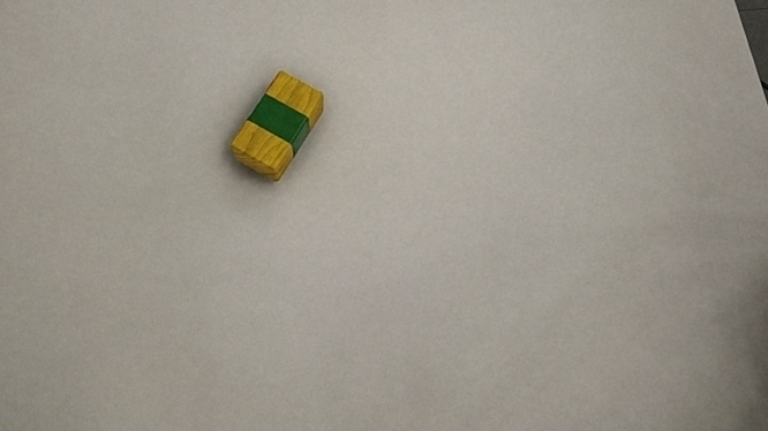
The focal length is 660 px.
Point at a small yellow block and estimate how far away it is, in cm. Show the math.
Position in the image: (288, 98)
Endpoints: (250, 168), (305, 83)
Span in the image = √((305 − 250)² + (168 − 83)²) = 101 px
True span ≈ 4.9 cm
Distance from the camera = focal length × true span ÷ span in the image = 660 × 4.9 ÷ 101 = 32.0 cm
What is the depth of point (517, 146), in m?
0.34
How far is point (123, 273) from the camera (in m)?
0.31
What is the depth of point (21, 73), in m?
0.33
